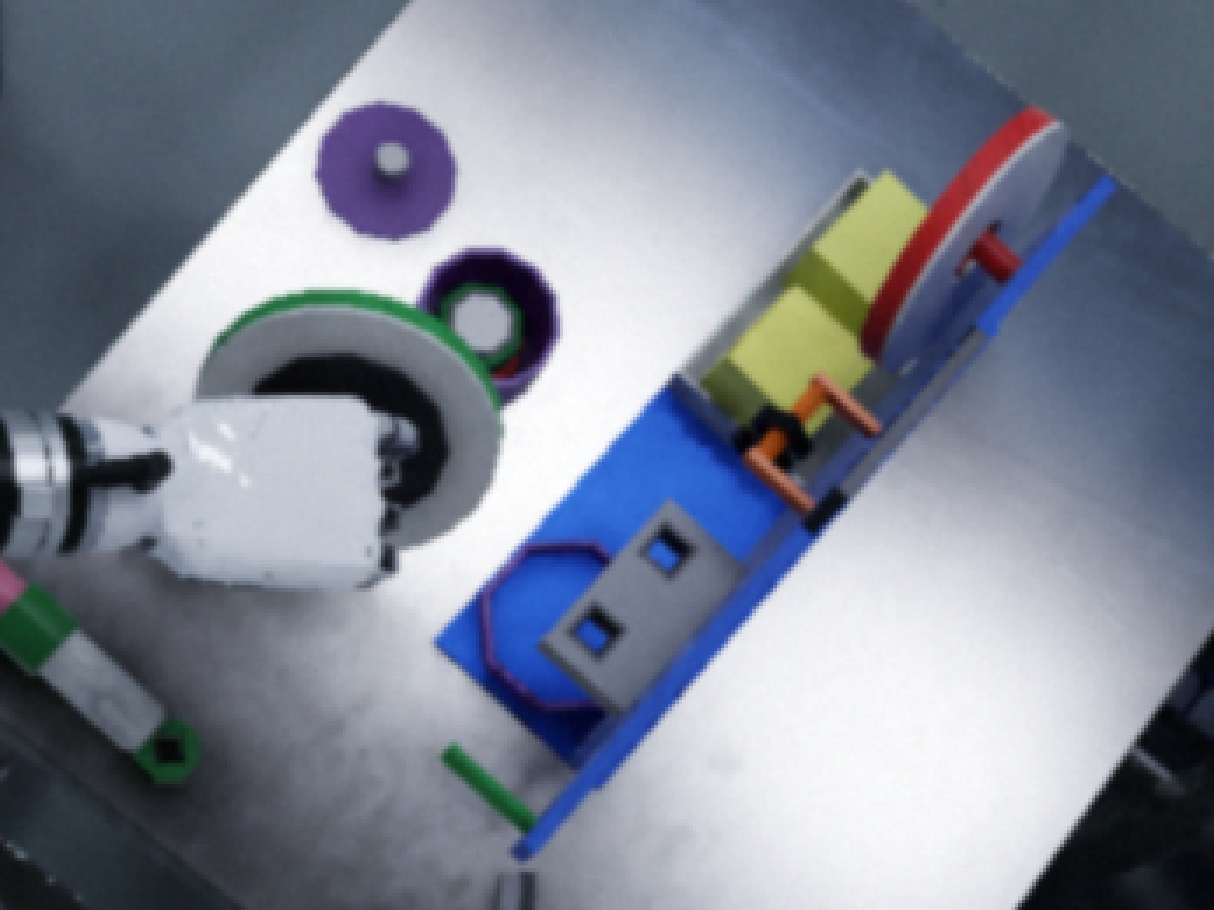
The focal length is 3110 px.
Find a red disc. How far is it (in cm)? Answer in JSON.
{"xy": [998, 187], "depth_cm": 141.9}
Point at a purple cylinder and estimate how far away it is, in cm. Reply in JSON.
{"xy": [386, 159], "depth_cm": 153.8}
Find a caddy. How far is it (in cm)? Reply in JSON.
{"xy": [690, 509], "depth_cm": 156.5}
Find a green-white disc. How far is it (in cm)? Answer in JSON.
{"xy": [337, 330], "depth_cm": 136.6}
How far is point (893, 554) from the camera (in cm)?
159.2
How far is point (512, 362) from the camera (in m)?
1.544
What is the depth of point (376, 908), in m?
1.504
